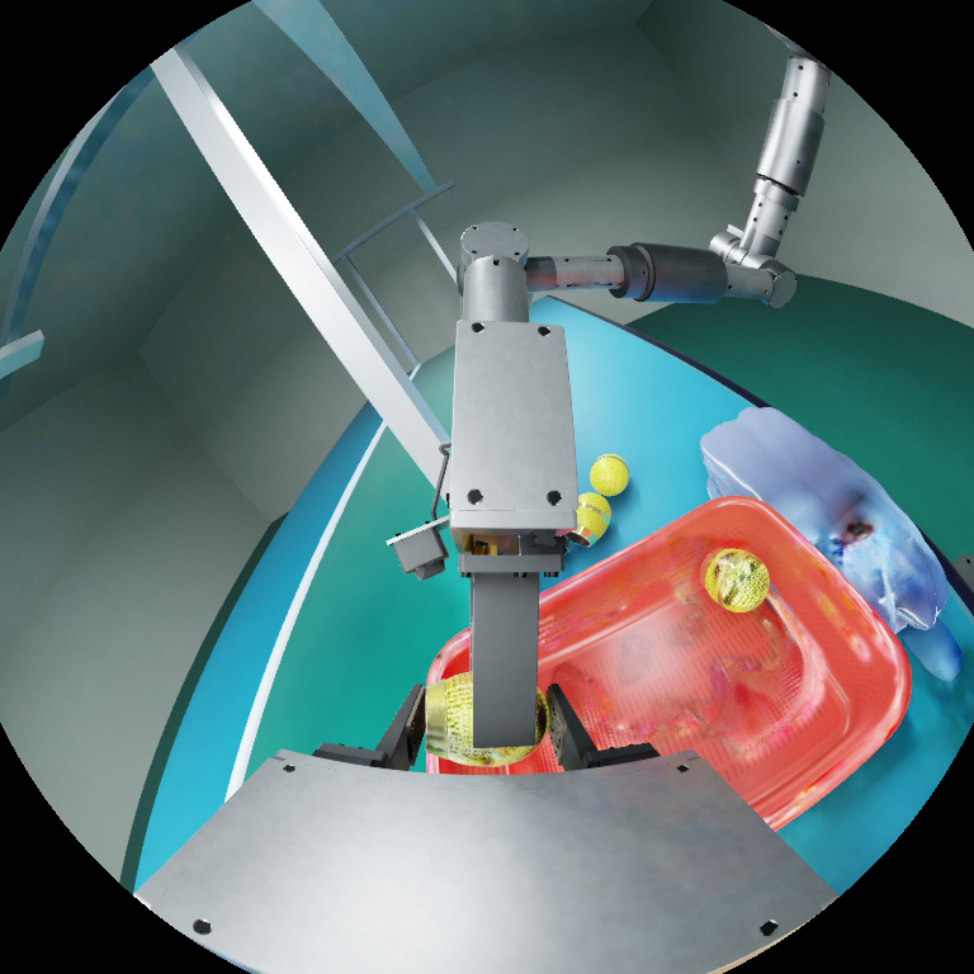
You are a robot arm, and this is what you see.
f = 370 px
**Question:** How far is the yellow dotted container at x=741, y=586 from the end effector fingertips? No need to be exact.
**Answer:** Approximately 0.22 metres

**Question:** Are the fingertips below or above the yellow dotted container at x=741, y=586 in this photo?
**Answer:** Below

